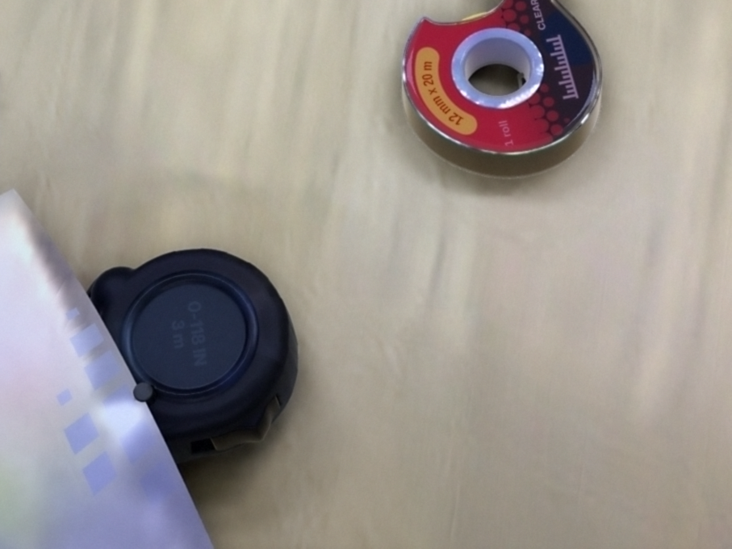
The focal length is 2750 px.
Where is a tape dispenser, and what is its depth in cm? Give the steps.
Position in the image: (556, 128)
Endpoints: (414, 26), (601, 84)
Span in the image = √((601 − 414)² + (84 − 26)²) = 196 px
Physical span ≈ 6.3 cm
Depth = focal length × physical span ÷ span in the image = 2750 × 6.3 ÷ 196 = 88.4 cm
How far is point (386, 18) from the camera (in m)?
0.911
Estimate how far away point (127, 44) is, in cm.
91.0
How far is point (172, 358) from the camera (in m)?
0.820
